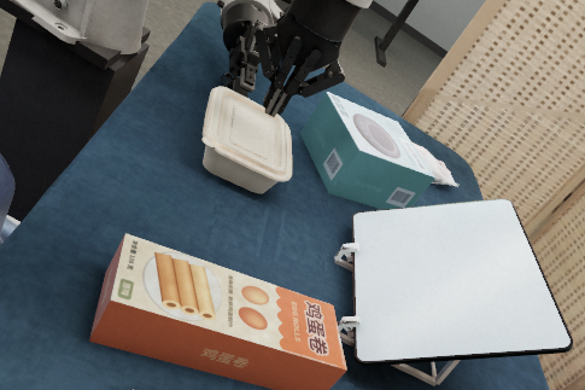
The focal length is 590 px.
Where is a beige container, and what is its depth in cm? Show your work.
Location: (233, 173)
Edge pixels: (204, 156), (268, 189)
Size in the image = √((268 - 204)² + (189 - 156)²) = 72 px
True size ≈ 9.3 cm
Depth = focal length · true size / size in the image = 590 · 9.3 / 72 = 76.2 cm
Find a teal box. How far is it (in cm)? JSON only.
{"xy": [373, 161], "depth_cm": 89.3}
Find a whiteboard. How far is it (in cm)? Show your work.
Location: (473, 260)
Edge pixels: (353, 288), (543, 274)
Size in the image = √((543 - 353)² + (288 - 274)²) = 191 px
True size ≈ 22.2 cm
Depth = focal length · true size / size in the image = 590 · 22.2 / 191 = 68.6 cm
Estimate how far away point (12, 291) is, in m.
0.48
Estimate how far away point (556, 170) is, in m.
1.52
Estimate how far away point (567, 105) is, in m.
1.42
